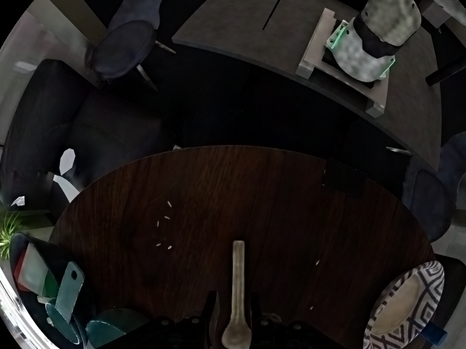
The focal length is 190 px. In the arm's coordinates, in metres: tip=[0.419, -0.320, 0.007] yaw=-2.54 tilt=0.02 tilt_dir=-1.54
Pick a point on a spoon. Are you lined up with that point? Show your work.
Spoon: pixel (240, 339)
Spot straight below the gripper: (236, 283)
Gap right in the image ≈ 0.002 m
Gap up in the image ≈ -0.082 m
Image right, in the arm's axes = (cos(yaw), sin(yaw)) = (cos(-2.54), sin(-2.54)) = (-0.824, -0.566)
Image up, in the arm's axes = (-sin(yaw), cos(yaw)) = (0.566, -0.824)
Move = gap right × image right + gap up × image up = 0.002 × (-0.824, -0.566) + (-0.082) × (0.566, -0.824) = (-0.048, 0.066) m
Target = tip + move = (0.419, -0.320) + (-0.048, 0.066) = (0.371, -0.254) m
Length of the move = √((-0.048)² + 0.066²) = 0.082 m
Lined up (within 0.02 m)? 0.082 ≥ 0.02, so no
